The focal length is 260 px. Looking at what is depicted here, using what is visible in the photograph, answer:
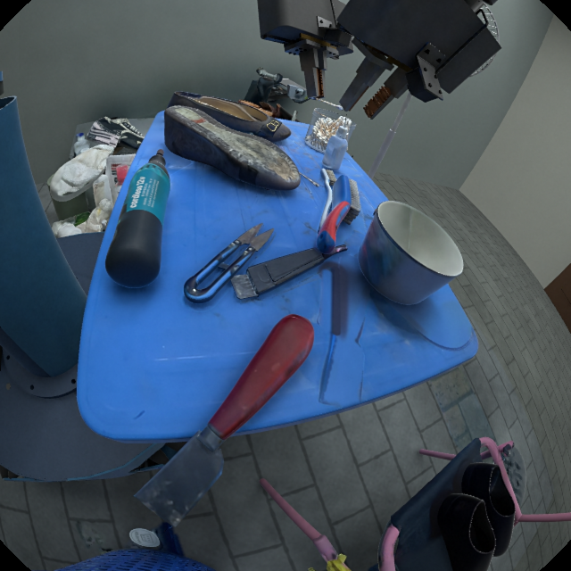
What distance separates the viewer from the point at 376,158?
94.5 centimetres

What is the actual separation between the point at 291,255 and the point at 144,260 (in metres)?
0.13

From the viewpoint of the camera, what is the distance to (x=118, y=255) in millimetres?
157

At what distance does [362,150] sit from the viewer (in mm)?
1681

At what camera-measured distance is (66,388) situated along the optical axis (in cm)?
28.7

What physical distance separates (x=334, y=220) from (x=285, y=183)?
88 mm

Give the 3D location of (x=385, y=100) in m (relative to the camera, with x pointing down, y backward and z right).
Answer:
(-0.186, -0.206, 0.101)

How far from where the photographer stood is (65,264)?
10.94 inches

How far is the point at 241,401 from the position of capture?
0.479 feet

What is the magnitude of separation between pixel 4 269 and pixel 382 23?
39.0cm

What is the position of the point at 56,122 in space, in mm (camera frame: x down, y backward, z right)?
(-769, -733, -1081)

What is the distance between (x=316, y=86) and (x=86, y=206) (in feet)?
3.45

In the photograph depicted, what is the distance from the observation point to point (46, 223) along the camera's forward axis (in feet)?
0.73

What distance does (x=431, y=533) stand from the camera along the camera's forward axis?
22.0cm

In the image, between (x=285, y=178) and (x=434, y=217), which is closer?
(x=285, y=178)

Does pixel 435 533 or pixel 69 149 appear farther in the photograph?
pixel 69 149

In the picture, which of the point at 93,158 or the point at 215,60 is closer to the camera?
the point at 93,158
